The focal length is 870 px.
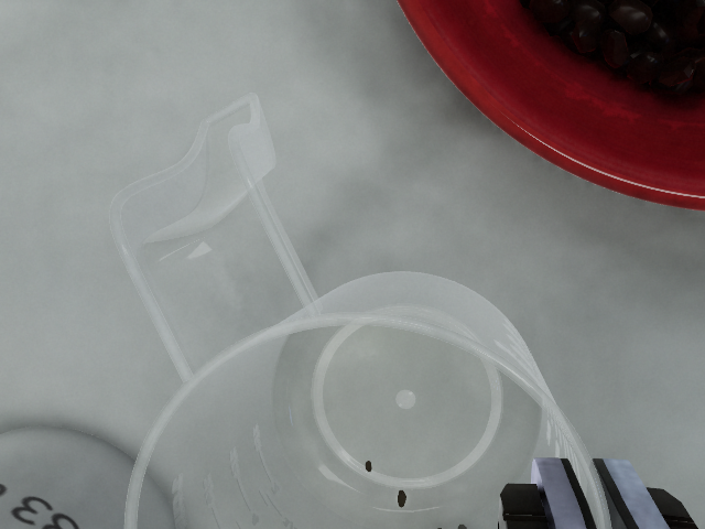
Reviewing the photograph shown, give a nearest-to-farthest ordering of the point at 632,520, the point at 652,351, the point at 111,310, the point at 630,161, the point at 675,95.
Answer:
the point at 632,520 < the point at 630,161 < the point at 675,95 < the point at 652,351 < the point at 111,310

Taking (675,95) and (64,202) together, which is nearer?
(675,95)

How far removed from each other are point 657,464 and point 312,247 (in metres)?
0.115

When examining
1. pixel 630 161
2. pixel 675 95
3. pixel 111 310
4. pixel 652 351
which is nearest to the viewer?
pixel 630 161

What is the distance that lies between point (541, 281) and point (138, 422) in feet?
0.416

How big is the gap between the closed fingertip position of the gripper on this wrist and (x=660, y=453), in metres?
0.091

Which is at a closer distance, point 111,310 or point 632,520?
point 632,520

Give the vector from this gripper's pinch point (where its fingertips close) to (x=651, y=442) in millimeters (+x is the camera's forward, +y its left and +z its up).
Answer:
(79, -42, -3)

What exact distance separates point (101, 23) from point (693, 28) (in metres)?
0.159

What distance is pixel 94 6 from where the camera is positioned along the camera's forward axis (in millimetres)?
244

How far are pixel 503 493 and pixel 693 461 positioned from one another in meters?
0.113

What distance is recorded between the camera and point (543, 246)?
0.236 meters

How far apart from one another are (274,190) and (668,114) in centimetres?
10.6

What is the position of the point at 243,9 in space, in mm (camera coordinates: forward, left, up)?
(238, 30, 70)

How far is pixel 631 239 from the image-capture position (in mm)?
232

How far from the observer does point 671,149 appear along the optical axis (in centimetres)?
18.9

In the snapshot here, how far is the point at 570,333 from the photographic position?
23.9 centimetres

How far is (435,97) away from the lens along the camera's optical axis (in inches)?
9.21

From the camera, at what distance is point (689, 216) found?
0.229m

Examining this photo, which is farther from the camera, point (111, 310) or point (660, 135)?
point (111, 310)

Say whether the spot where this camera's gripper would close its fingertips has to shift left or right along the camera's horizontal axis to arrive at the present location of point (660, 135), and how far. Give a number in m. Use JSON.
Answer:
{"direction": "right", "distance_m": 0.028}

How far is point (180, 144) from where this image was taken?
0.810ft

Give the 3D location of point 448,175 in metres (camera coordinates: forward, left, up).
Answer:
(0.237, -0.026, 0.024)

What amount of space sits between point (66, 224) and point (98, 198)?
0.042 feet

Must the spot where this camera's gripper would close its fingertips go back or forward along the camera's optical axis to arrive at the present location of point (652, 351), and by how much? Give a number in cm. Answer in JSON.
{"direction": "forward", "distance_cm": 7.4}

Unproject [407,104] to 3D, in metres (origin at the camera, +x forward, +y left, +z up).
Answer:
(0.235, -0.015, 0.044)

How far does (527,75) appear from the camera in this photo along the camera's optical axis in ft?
0.636
